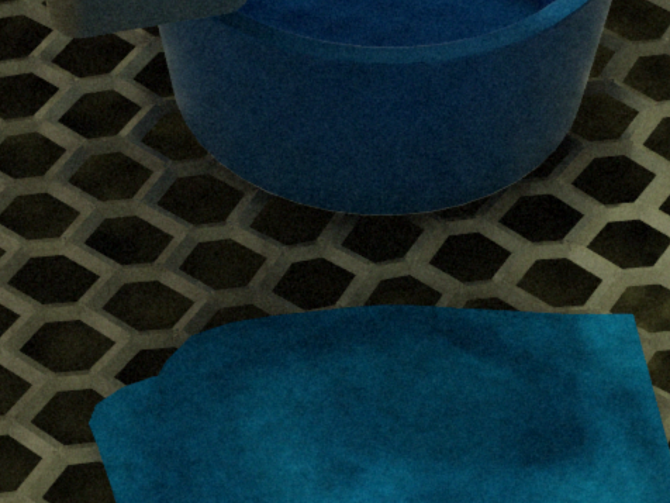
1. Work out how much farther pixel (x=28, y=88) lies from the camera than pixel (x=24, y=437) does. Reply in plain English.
Approximately 12.1 cm.
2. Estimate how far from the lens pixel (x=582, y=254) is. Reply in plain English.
83.6 cm.
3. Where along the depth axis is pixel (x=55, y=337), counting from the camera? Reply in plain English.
Maybe 85.2 cm.
